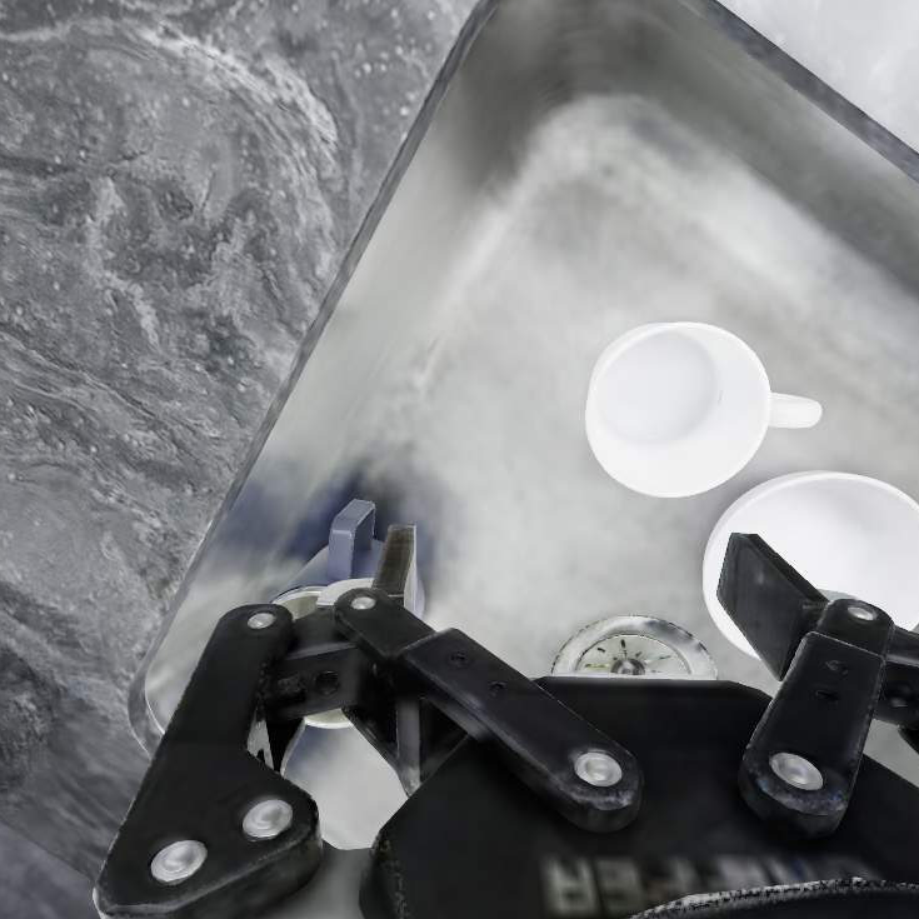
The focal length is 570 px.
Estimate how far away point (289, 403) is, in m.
0.253
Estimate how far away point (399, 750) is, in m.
0.102
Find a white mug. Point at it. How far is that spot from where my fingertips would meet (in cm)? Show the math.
Where the fingertips would meet: at (565, 538), depth ≈ 17.2 cm
White mug: at (714, 393), depth ≈ 32.6 cm
Forward = object depth - fingertip depth = 32.6 - 17.2 = 15.4 cm
Right of the fingertips ≈ 11.3 cm
Down from the fingertips ≈ -7.8 cm
Total distance = √(forward² + right² + down²) = √(15.4² + 11.3² + (-7.8)²) = 20.6 cm
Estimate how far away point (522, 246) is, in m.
0.327
